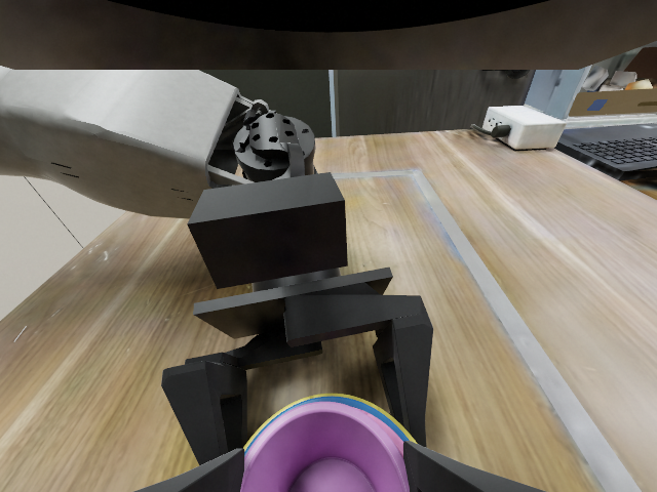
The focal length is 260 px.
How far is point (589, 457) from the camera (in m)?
0.14
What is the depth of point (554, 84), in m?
1.32
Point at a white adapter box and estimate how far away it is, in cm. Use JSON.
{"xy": [538, 135], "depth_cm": 46.3}
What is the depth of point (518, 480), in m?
0.14
